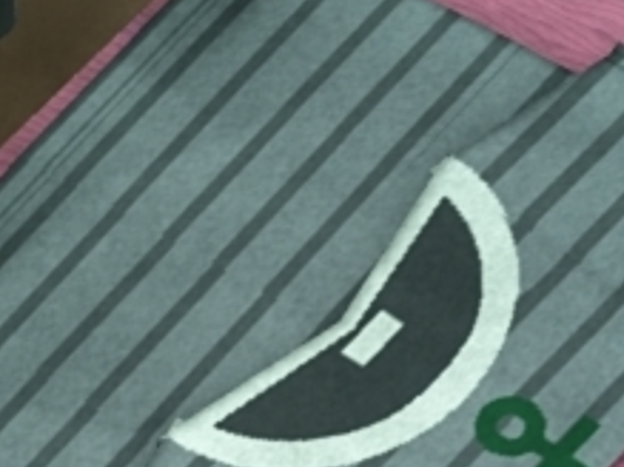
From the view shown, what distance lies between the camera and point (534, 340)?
47.24 inches

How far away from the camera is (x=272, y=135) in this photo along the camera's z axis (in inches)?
50.66

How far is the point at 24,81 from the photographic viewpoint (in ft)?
4.734

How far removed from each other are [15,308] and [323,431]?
14.4cm

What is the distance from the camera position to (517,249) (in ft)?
4.023

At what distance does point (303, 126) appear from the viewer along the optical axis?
1287mm

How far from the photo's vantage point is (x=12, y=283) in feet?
4.132

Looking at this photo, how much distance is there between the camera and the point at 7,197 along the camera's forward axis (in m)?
1.287

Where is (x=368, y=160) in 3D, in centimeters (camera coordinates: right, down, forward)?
(2.3, -2.9, 127.1)

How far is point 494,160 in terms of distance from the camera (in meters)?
1.252

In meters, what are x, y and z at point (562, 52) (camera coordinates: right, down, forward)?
(0.102, -0.073, 1.297)

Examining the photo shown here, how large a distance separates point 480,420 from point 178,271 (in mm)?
145

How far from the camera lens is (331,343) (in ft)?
3.982

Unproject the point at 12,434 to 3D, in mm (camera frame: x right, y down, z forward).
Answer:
(-115, 77, 1214)
